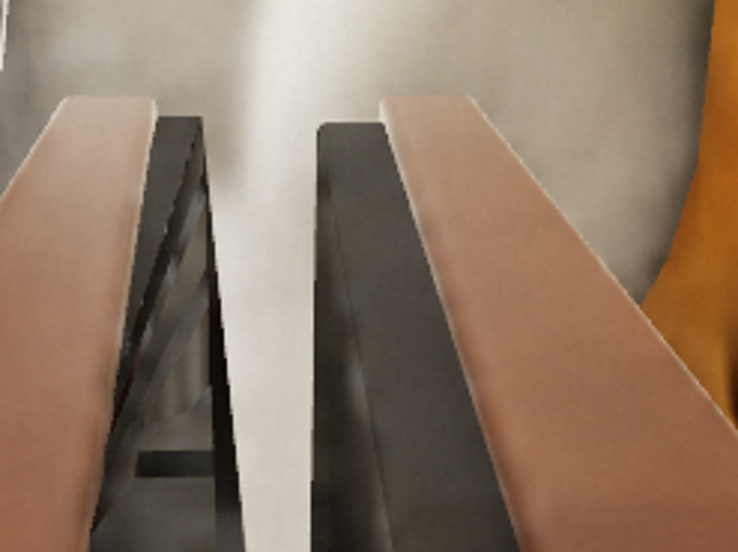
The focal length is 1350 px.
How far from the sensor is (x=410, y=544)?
0.032 meters

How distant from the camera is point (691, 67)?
0.306 ft

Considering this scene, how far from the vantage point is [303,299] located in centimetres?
9.2

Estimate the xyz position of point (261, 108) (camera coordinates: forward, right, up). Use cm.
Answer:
(8.3, -0.7, 1.0)

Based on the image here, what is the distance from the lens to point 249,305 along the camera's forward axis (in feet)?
0.298

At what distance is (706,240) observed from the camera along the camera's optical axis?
3.72 inches

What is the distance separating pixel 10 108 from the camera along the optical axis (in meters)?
0.077

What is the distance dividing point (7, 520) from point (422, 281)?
1.9 cm

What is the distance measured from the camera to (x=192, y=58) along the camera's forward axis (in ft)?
0.260

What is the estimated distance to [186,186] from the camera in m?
0.054

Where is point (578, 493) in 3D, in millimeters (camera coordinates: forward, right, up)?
(33, 5, -5)

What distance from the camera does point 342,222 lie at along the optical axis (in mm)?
51

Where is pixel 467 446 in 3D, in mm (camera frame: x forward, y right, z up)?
(36, 3, -5)
